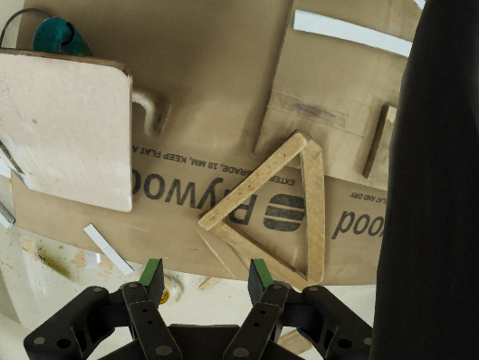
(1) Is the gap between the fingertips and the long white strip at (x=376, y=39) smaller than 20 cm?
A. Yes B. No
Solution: B
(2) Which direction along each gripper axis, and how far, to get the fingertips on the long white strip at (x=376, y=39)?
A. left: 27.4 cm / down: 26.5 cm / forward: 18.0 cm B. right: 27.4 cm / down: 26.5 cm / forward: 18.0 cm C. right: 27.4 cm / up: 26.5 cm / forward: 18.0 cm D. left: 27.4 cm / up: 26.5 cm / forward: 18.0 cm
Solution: C
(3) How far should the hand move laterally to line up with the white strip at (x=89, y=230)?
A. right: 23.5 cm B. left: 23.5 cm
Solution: B
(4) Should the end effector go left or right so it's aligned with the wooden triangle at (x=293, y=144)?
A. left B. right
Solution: B
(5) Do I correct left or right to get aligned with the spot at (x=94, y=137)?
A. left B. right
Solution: A
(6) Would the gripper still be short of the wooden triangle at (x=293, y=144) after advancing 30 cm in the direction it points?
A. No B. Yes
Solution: A
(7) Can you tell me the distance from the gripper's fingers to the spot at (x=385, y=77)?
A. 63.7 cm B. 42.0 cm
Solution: B
